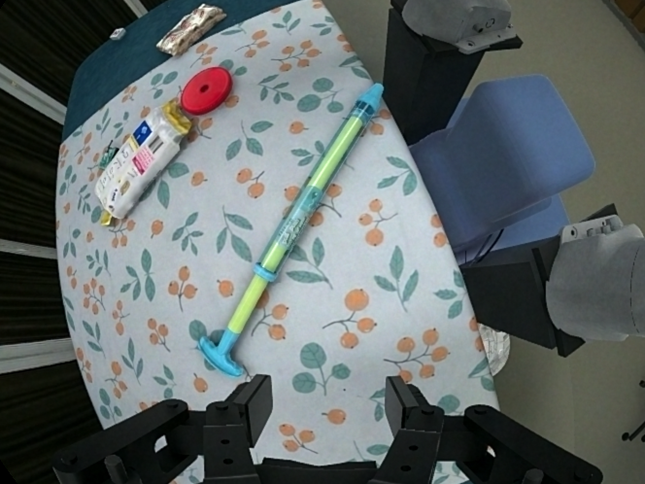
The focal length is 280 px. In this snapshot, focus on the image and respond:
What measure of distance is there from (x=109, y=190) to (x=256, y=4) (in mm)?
465

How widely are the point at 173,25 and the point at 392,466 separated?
787 mm

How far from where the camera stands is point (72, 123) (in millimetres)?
470

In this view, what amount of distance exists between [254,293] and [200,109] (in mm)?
302

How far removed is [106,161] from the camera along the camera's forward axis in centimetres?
40.3

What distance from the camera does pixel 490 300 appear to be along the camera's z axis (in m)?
0.476

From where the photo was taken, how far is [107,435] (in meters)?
0.051

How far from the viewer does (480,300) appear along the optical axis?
526mm

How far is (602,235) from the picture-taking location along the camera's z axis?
0.687 feet

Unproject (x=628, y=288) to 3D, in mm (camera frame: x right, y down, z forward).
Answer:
(295, 49, 151)

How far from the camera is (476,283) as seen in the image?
523 millimetres

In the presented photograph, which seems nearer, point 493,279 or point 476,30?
point 476,30

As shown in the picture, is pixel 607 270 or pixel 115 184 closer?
pixel 607 270

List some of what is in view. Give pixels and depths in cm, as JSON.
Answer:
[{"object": "shiny cream snack packet", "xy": [170, 44], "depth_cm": 40.5}, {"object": "red round disc", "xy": [208, 99], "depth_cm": 38.6}]

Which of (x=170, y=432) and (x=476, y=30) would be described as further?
(x=476, y=30)

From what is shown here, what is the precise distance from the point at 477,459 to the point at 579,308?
298 mm

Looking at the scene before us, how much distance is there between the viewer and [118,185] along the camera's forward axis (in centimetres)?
37.0

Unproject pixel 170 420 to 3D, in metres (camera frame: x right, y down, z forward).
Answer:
(-0.052, 0.060, 0.071)
